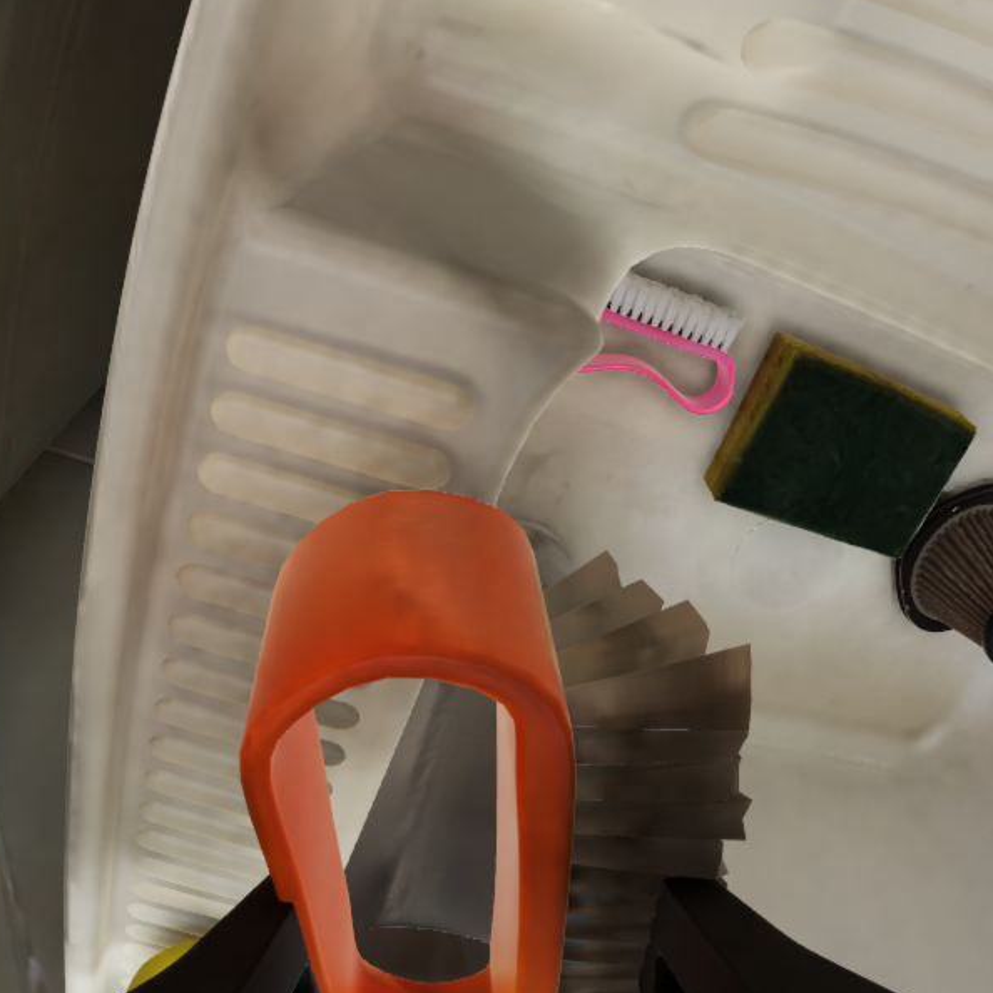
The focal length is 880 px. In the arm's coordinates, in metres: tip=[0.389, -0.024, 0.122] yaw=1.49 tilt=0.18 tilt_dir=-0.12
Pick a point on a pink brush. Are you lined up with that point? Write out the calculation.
Pink brush: pixel (636, 296)
Going straight down, the gripper lands at: (468, 479)
Offset right in the picture ~ 0.071 m
Offset up in the picture ~ -0.009 m (measured in the arm's xy plane; from this camera angle, the point appears above the landing spot)
Picture right, in the arm's axes = (cos(yaw), sin(yaw)) = (cos(1.49), sin(1.49)) = (0.081, 0.997)
Picture up, in the arm's axes = (-sin(yaw), cos(yaw)) = (-0.997, 0.081)
Move = offset right * picture right + offset up * picture up = 0.071 * (0.081, 0.997) + (-0.009) * (-0.997, 0.081) = (0.015, 0.070) m
Goal = tip + move = (0.389, -0.024) + (0.015, 0.070) = (0.404, 0.046) m
Length of the move = sqrt(0.015**2 + 0.070**2) = 0.072 m
Lined up (within 0.02 m)? 0.072 >= 0.02, so no
